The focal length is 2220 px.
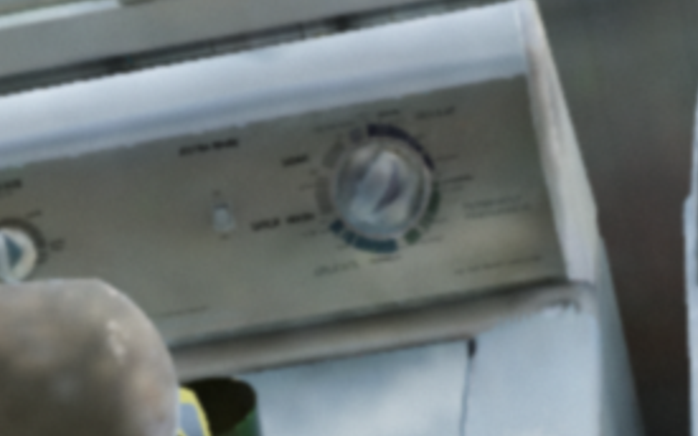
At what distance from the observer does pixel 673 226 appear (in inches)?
76.05

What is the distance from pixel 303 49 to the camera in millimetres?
1660

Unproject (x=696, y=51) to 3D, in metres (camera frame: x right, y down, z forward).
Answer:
(0.290, -0.139, 1.846)

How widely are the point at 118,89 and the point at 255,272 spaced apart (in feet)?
0.590

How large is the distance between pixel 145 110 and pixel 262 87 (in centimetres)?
9.1

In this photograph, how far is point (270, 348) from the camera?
1.644 m

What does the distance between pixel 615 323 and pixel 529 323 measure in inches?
5.72

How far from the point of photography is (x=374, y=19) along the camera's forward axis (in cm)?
186.2

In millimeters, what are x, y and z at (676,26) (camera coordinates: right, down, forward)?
(272, -159, 1837)

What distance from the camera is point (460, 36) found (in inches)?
63.94

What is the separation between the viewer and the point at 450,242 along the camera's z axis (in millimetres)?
1604

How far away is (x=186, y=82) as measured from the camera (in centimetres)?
167.0

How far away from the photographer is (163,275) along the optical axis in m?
1.647
